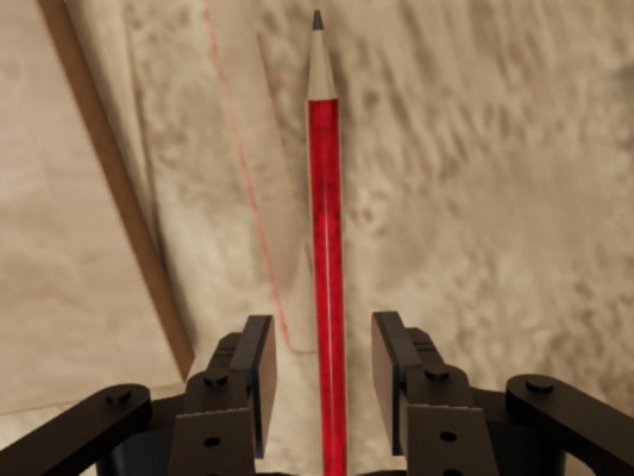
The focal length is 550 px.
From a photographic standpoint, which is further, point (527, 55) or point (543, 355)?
point (543, 355)

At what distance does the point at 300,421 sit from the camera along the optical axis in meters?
0.198

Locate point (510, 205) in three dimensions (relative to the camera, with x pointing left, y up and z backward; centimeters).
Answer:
(-6.0, 1.0, -17.3)

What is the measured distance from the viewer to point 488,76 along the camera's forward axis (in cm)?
16.0

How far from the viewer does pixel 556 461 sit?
10.4 cm

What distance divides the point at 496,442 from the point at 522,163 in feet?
0.301

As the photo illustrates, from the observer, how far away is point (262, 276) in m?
0.180

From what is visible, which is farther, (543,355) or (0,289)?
(543,355)

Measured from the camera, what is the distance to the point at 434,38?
0.157m

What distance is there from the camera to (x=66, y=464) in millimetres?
88

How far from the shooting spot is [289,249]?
17.7 cm

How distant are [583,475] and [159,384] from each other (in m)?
0.156

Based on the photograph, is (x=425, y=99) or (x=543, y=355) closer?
(x=425, y=99)

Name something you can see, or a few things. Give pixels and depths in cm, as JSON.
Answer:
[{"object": "red pencil", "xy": [327, 210], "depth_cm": 16.3}]

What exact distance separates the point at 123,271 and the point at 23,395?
0.184 ft

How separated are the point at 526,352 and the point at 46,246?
156mm

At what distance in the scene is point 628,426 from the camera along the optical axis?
93 mm

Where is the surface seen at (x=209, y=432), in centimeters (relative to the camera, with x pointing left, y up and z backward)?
(1.7, -3.0, -8.5)
